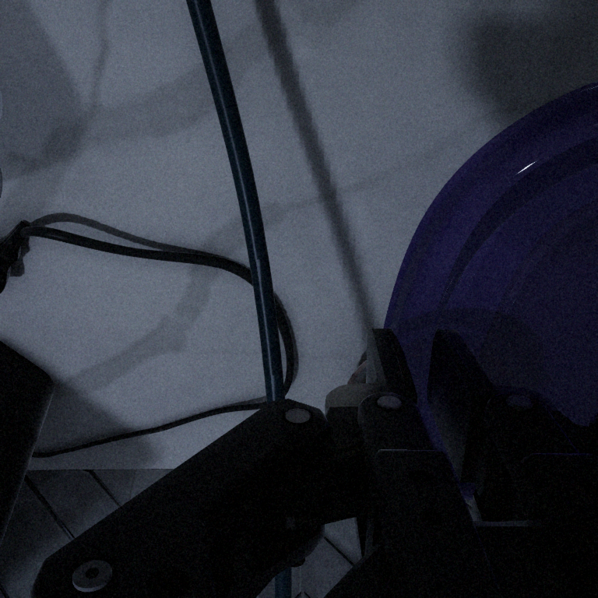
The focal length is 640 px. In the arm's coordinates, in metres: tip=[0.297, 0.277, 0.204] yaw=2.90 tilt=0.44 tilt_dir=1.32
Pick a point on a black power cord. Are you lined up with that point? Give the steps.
Black power cord: pixel (14, 244)
Spot straight below the gripper: (365, 56)
Error right in the image ≈ -0.193 m
Error up in the image ≈ -0.112 m
Image right, in the arm's axes = (cos(yaw), sin(yaw)) = (cos(2.90), sin(2.90)) = (-0.971, 0.239)
Image up, in the arm's axes = (-sin(yaw), cos(yaw)) = (-0.239, -0.971)
Move = error right * image right + error up * image up = -0.193 * (-0.971, 0.239) + (-0.112) * (-0.239, -0.971) = (0.214, 0.063) m
New position = tip + move = (0.297, 0.277) + (0.214, 0.063) = (0.511, 0.340) m
Length of the move = sqrt(0.214^2 + 0.063^2) = 0.223 m
Lined up (within 0.02 m)? 0.223 >= 0.02, so no
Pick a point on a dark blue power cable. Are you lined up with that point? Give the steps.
Dark blue power cable: pixel (229, 110)
Spot straight below the gripper: (365, 56)
Error right in the image ≈ -0.058 m
Error up in the image ≈ 0.005 m, after correcting for the viewing angle (in raw pixels, the point is below the landing spot)
Image right, in the arm's axes = (cos(yaw), sin(yaw)) = (cos(2.90), sin(2.90)) = (-0.971, 0.239)
Image up, in the arm's axes = (-sin(yaw), cos(yaw)) = (-0.239, -0.971)
Move = error right * image right + error up * image up = -0.058 * (-0.971, 0.239) + 0.005 * (-0.239, -0.971) = (0.055, -0.019) m
New position = tip + move = (0.297, 0.277) + (0.055, -0.019) = (0.352, 0.258) m
Length of the move = sqrt(0.055^2 + (-0.019)^2) = 0.058 m
Lined up (within 0.02 m)? 0.058 >= 0.02, so no
